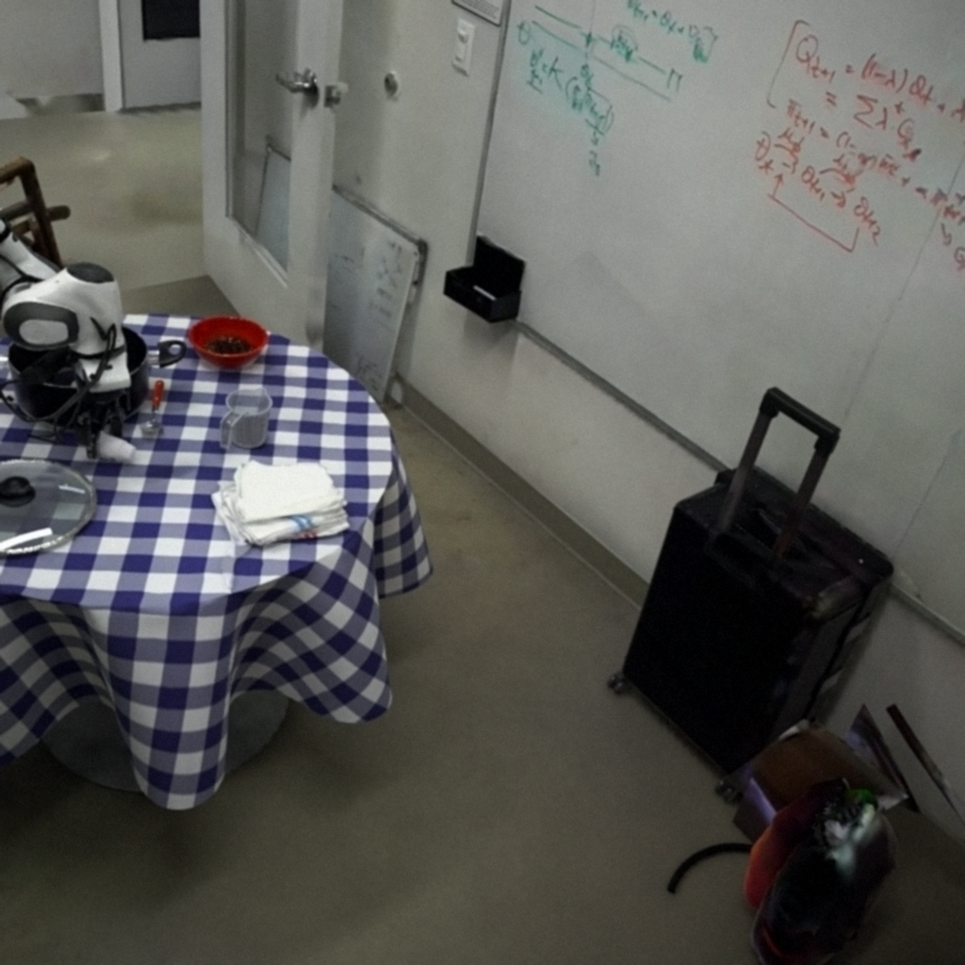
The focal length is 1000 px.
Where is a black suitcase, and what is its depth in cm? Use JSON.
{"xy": [744, 651], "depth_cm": 211.7}
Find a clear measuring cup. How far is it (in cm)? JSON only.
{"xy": [241, 422], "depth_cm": 184.2}
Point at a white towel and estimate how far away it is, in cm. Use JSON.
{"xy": [277, 502], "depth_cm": 170.5}
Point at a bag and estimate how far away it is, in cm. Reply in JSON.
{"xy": [823, 882], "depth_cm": 182.0}
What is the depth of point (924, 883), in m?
2.218
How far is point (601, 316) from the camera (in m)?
2.552
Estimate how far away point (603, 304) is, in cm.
253.5
